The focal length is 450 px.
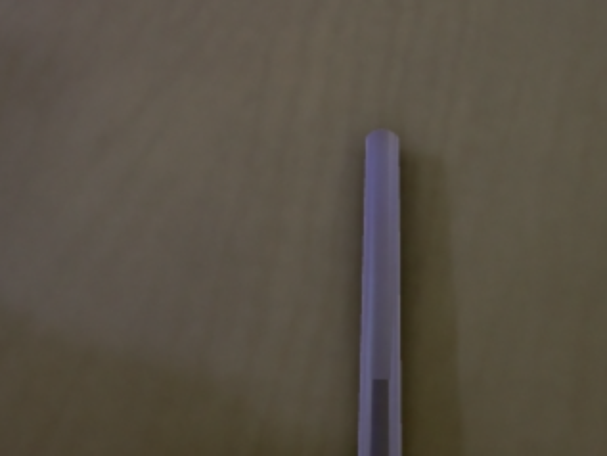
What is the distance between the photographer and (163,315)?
0.134m

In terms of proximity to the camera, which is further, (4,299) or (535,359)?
(4,299)

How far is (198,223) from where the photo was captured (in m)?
0.144

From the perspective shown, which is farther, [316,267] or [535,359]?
[316,267]

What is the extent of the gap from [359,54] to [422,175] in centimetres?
5.3

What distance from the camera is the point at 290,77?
160mm

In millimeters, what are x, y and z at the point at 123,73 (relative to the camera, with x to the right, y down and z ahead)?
(-59, -53, 172)

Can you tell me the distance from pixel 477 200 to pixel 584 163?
0.123 ft

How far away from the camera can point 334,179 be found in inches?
5.58

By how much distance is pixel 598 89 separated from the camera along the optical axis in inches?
5.44

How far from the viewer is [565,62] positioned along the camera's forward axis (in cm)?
14.4

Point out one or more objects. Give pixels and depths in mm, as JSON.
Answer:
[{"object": "thin pen", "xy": [382, 251], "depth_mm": 119}]

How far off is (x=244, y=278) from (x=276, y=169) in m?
0.036

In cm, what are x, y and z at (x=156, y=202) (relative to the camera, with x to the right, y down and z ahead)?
(-4.2, -0.8, 14.9)

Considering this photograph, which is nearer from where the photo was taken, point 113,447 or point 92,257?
point 113,447

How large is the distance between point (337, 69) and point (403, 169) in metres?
0.045

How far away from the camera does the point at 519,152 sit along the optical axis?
0.440 feet

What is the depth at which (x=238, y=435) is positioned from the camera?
0.386 feet
